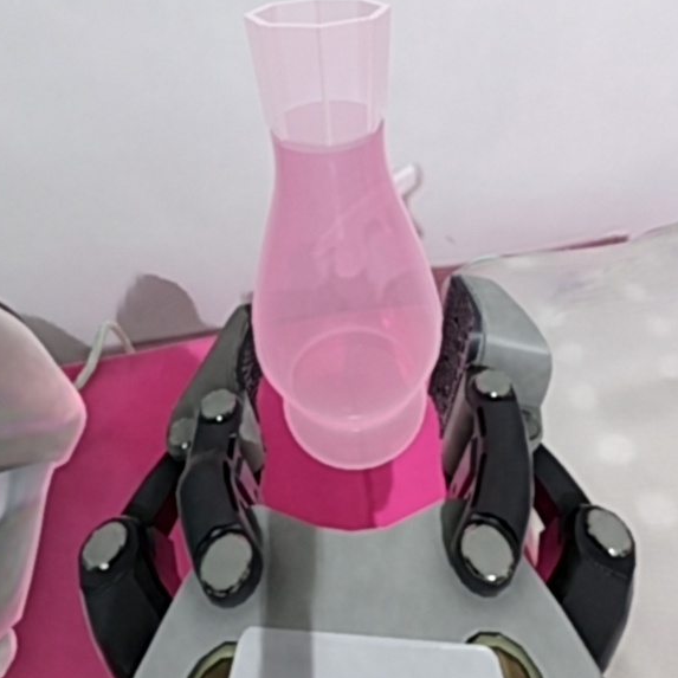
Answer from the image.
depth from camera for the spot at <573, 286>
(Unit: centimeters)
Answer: 20.2 centimeters
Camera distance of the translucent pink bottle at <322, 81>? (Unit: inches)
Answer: 2.0 inches
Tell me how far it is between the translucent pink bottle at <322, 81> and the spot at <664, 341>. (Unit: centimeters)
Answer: 21.7 centimeters
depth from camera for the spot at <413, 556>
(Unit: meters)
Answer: 0.067 meters
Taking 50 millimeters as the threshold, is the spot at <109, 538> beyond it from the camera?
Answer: yep
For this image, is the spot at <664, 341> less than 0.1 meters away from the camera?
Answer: nope
